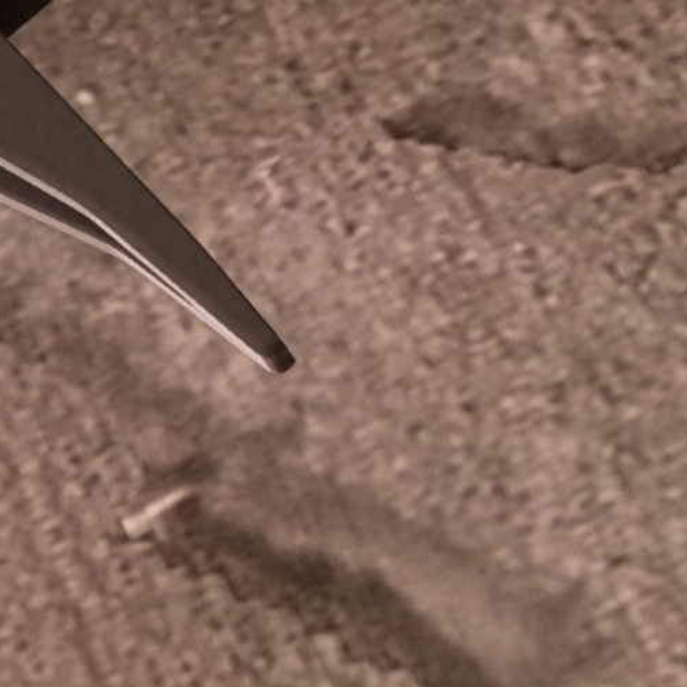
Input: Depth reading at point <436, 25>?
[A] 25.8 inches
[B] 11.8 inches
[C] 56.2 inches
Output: [A] 25.8 inches
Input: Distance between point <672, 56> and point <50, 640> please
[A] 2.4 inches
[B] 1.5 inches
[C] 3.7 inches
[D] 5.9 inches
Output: [D] 5.9 inches
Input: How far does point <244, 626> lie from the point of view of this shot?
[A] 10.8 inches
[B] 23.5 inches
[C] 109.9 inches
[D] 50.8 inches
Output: [B] 23.5 inches
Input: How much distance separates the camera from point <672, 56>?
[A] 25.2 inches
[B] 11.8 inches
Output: [A] 25.2 inches
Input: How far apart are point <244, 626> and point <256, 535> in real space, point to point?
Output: 0.7 inches.
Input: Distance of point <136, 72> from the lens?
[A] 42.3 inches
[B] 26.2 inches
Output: [B] 26.2 inches
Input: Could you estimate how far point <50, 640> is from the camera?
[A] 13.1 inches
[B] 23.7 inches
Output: [B] 23.7 inches
